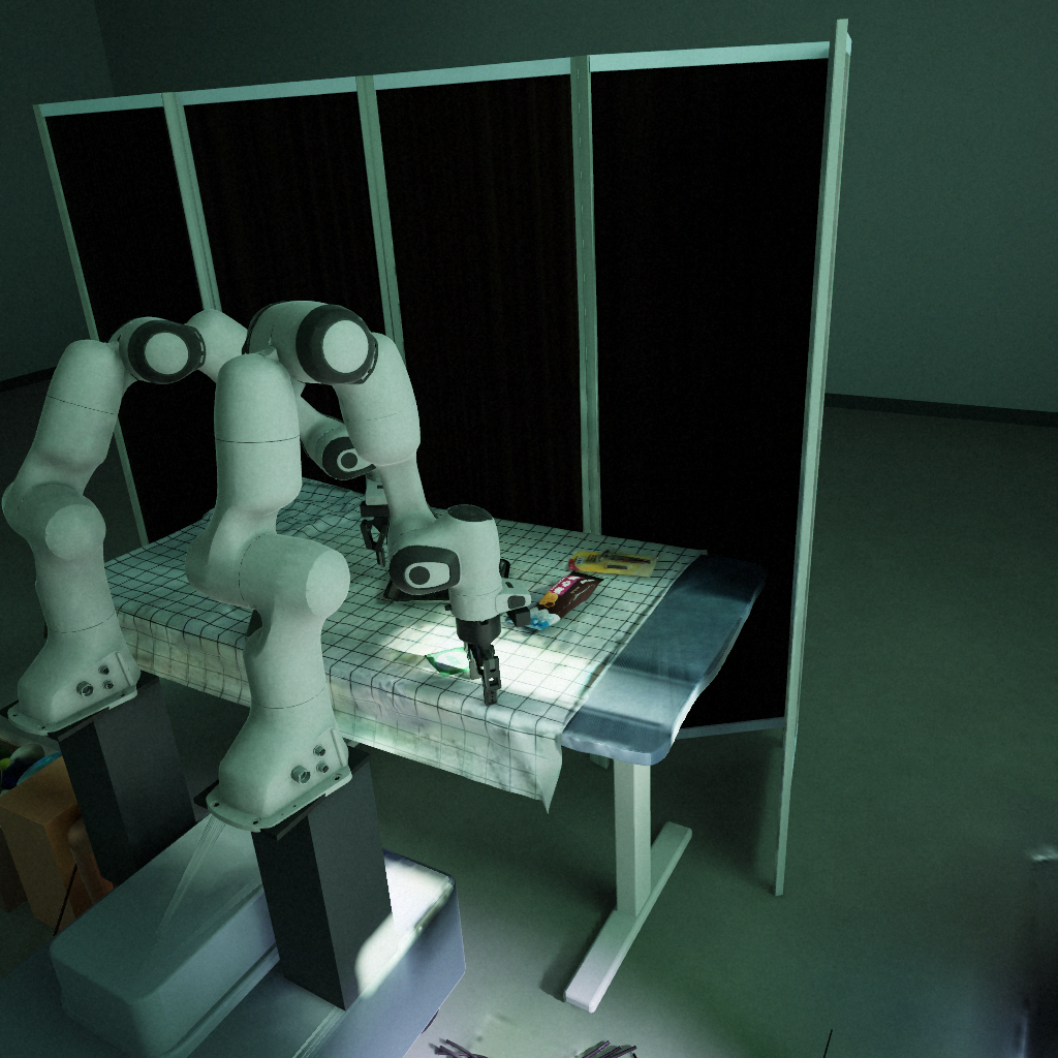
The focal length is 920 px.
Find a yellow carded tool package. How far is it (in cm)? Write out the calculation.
Location: (641, 563)
Edge pixels: (572, 556), (655, 564)
Size in the image = sqrt((655 - 572)^2 + (564 - 556)^2) = 83 px
Physical size: about 18.8 cm
Depth = focal length * physical size / size in the image = 920 * 18.8 / 83 = 208.4 cm
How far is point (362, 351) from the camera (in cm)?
120.6
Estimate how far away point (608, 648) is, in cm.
169.7
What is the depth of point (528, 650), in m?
1.706
